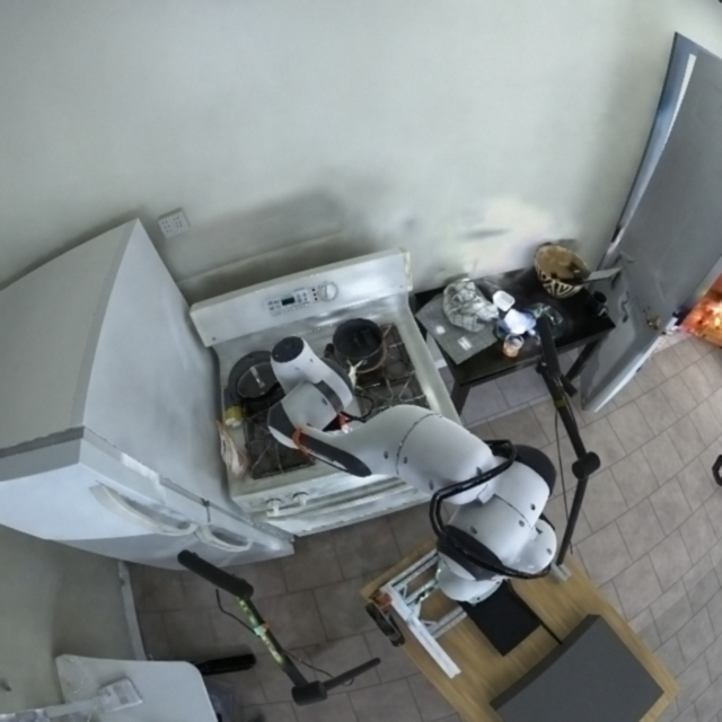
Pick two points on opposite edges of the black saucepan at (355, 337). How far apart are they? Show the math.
Actual size ≈ 18.2 cm
Opposite edges: (347, 320), (371, 367)
Apparent size = √((371 − 347)² + (367 − 320)²) = 53 px
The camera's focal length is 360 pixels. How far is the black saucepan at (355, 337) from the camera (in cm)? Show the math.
Distance = focal length × actual size / apparent size = 360 × 18.2 / 53 = 123.6 cm
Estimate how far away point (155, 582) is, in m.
1.61
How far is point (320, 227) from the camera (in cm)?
124.1
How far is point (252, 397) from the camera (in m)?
1.12
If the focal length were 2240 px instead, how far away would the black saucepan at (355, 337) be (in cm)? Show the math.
Distance = focal length × actual size / apparent size = 2240 × 18.2 / 53 = 769.2 cm
